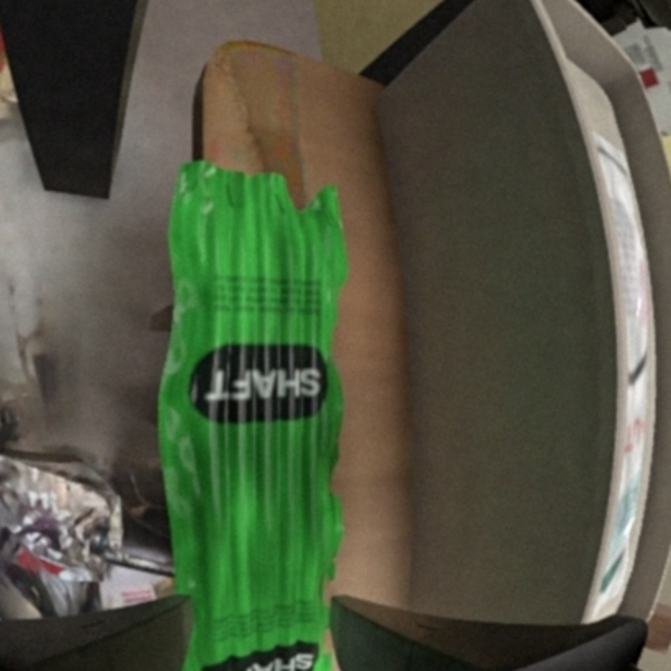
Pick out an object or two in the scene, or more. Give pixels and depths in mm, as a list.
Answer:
- crumpled silvery plastic bag (66, 537): 542 mm
- grey plastic box (490, 141): 114 mm

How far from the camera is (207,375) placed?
0.389 ft

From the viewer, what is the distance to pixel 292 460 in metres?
0.13

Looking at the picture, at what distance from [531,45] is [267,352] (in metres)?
0.12

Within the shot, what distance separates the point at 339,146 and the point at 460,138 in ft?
0.16

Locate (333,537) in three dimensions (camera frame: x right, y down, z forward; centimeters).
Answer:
(0.1, 7.5, 14.4)

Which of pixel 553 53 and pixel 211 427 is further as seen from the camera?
pixel 211 427

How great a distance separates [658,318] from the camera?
0.15 metres

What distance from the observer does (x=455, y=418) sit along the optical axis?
0.14m

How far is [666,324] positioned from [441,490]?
0.410ft

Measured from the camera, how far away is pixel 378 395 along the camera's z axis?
0.514 feet

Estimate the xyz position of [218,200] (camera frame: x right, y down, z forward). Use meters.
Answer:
(-0.036, -0.042, 0.122)

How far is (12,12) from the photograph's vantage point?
0.704 ft

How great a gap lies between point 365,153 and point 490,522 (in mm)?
144

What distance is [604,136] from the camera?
13.6 cm

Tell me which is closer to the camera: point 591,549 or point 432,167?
point 591,549

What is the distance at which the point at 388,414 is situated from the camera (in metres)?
0.16

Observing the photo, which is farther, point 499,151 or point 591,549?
point 499,151
